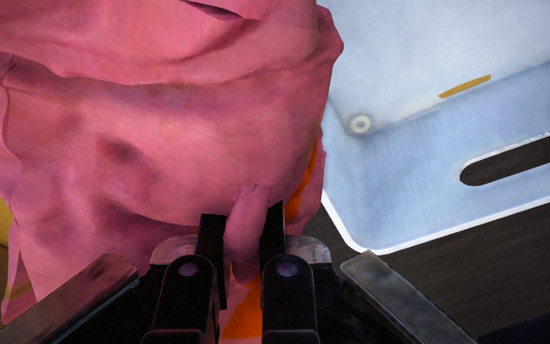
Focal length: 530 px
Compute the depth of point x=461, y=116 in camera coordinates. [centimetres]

The depth is 48.3cm.

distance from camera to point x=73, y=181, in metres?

About 0.147m from the camera.

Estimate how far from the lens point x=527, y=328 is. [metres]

1.768m, roughly.

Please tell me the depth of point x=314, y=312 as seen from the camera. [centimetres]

Roughly 11.9cm from the viewpoint.

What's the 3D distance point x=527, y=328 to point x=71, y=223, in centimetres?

~191.4cm

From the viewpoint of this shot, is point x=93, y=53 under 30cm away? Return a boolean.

True

